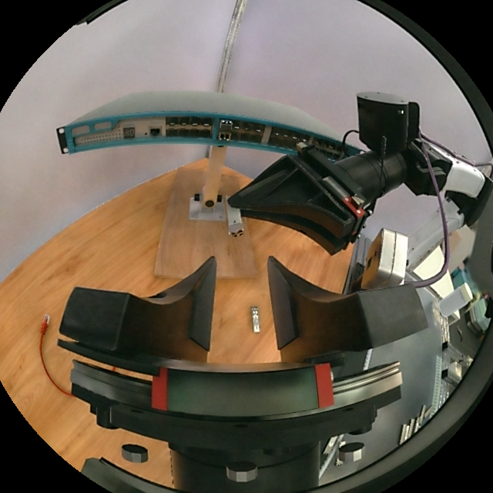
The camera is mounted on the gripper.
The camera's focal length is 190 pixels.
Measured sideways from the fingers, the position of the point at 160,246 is 188 mm to the left.
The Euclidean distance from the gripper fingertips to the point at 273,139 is 201 mm.
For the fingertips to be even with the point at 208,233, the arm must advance 231 mm.
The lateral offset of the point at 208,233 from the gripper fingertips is 85 mm to the left.
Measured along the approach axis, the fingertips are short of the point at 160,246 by 170 mm.
